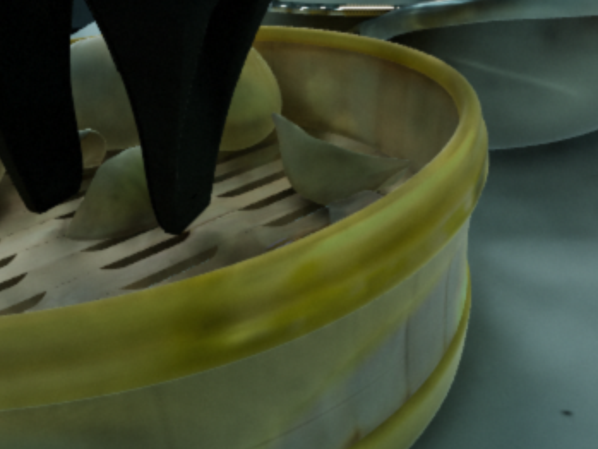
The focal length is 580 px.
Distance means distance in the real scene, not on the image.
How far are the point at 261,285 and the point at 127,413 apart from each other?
0.030 m

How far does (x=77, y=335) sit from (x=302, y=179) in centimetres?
12.2

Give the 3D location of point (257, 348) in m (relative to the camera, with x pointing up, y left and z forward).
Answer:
(-0.020, 0.007, 0.092)

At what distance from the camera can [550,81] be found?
25.4 centimetres

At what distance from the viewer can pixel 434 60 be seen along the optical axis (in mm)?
191

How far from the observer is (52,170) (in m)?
0.184

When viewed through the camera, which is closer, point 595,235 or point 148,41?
point 148,41

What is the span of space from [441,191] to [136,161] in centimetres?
11.1

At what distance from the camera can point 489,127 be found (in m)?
0.273

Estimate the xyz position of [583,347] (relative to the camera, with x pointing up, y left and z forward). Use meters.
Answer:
(-0.036, -0.082, 0.172)

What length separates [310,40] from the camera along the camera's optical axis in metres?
0.242

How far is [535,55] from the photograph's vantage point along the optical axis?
246mm

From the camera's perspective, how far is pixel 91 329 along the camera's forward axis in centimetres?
8.2

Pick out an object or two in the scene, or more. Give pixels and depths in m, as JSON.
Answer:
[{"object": "pale green dumpling", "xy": [312, 165], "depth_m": 0.192}]

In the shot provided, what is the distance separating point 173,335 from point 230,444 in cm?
2.9

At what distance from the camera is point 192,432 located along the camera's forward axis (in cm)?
9.7
